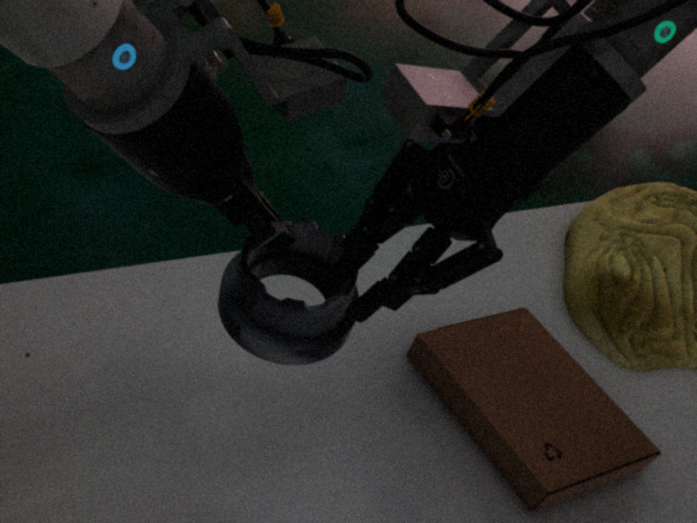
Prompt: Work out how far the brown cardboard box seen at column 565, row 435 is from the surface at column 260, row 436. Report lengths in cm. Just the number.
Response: 35.0

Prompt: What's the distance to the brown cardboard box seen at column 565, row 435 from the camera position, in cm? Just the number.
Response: 84.3

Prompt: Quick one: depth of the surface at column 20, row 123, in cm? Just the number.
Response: 204.1

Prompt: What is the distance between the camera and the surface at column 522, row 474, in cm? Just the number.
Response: 81.5

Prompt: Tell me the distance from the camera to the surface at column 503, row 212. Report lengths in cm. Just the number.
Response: 50.4

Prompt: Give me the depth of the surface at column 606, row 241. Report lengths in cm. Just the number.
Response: 107.3

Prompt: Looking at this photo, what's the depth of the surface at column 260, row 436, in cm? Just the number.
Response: 81.0

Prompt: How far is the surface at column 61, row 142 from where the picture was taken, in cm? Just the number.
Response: 202.8

